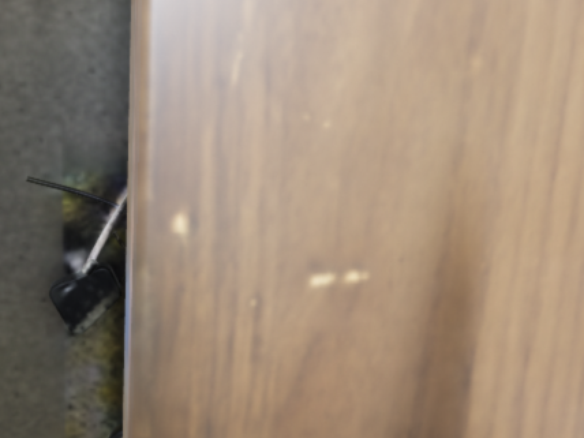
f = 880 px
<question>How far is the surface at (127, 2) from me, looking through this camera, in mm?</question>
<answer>Maybe 1001 mm.</answer>
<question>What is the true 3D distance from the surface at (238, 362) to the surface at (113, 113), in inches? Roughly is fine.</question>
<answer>34 in</answer>
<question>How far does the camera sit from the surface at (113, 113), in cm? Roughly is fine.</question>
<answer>103 cm.</answer>
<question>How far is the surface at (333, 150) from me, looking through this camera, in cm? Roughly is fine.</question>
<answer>About 19 cm.</answer>
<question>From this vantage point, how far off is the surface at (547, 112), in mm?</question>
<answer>194 mm or so.</answer>
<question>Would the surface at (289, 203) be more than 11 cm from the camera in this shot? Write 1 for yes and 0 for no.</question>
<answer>1</answer>
